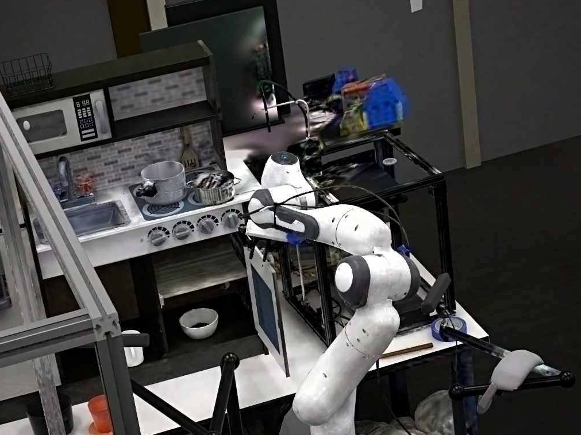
The surface at 164,46 and the blue box at 381,107: distance?
a) 0.7 metres
b) 1.5 metres
Answer: a)
Estimate the distance between the camera and the metal pot at 212,182.
a) 18.2 metres
b) 8.7 metres
c) 4.2 metres
Answer: c)
The grey pot at 156,188: more than 1.9 metres from the lens or not?
a) Yes
b) No
Answer: a)
How far back from the lens is the yellow box at 348,124?
a) 9.6 metres
b) 4.6 metres
Answer: b)
If I'm looking through this camera, how far away is the surface at 164,46?
a) 4.5 metres
b) 7.8 metres
Answer: a)
The oven door at 266,318 is how far from the camera?
a) 7.9 metres
b) 4.2 metres
Answer: b)
Along the viewing direction, how far away is the blue box at 381,107?
a) 8.8 metres
b) 4.6 metres
Answer: b)
